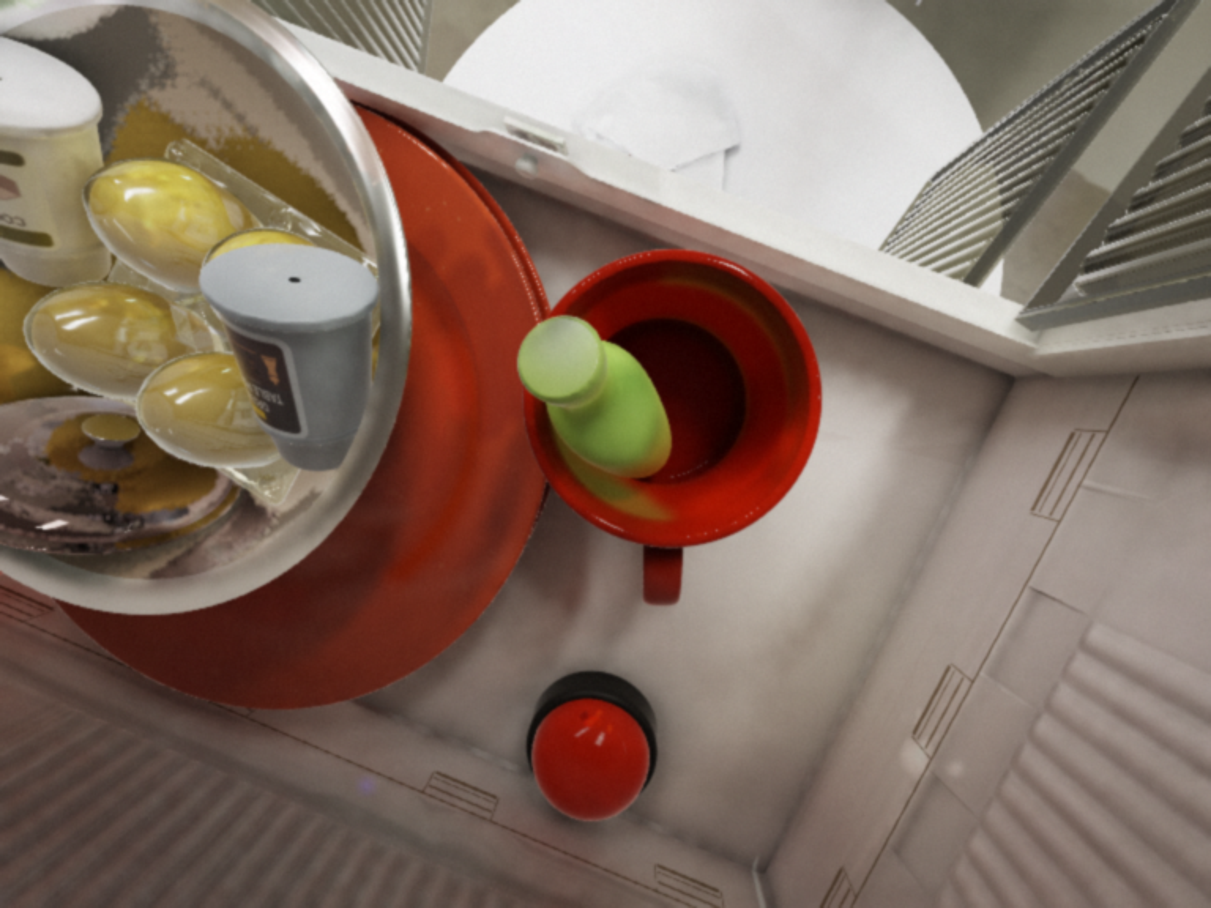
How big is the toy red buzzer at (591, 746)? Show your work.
Real size ≈ 6.3 cm
Edge pixels: (526, 746), (657, 746)
Apparent size = 657 - 526 = 131 px
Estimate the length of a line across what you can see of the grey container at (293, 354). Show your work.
Real size ≈ 4.2 cm
Edge pixels: (241, 377), (372, 322)
Apparent size = √((372 - 241)² + (377 - 322)²) = 142 px
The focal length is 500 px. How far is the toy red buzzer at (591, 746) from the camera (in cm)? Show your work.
Depth = focal length × real size / apparent size = 500 × 6.3 / 131 = 24.0 cm
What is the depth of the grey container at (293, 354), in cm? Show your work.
Depth = focal length × real size / apparent size = 500 × 4.2 / 142 = 14.8 cm
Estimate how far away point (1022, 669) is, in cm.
17.1
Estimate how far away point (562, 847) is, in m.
0.230
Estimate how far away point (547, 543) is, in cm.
24.7
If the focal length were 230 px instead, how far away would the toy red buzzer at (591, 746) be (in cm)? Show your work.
Depth = focal length × real size / apparent size = 230 × 6.3 / 131 = 11.1 cm
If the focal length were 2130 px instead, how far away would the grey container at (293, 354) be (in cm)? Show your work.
Depth = focal length × real size / apparent size = 2130 × 4.2 / 142 = 63.0 cm
